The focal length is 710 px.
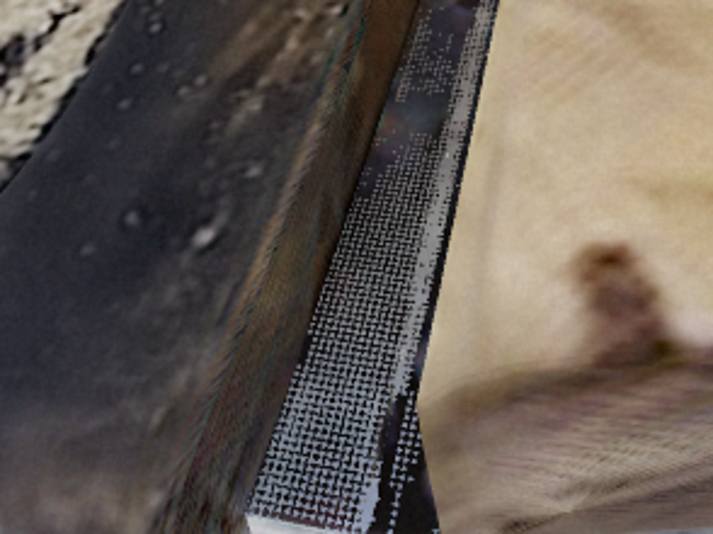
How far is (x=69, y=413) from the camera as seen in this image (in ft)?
0.523

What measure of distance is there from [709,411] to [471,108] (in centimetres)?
17.2

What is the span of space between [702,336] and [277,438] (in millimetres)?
135

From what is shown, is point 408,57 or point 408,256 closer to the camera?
point 408,256

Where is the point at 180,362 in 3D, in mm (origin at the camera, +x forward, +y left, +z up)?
(162, 37, -20)

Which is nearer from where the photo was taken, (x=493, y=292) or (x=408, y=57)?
(x=493, y=292)

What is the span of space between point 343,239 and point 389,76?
0.223ft

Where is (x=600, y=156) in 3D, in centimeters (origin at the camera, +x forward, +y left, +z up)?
(9.8, -3.5, 1.6)

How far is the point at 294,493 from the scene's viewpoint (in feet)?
0.620

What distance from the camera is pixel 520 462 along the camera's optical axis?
114 mm

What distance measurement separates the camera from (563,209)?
9.4 cm

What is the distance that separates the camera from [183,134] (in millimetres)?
198

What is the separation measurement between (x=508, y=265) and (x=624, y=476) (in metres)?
0.055

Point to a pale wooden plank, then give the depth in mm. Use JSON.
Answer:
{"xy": [670, 273], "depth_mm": 87}

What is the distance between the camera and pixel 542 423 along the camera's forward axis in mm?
99

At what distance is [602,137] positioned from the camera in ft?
0.326

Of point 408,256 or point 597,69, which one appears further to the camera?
point 408,256

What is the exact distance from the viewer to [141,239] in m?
0.181
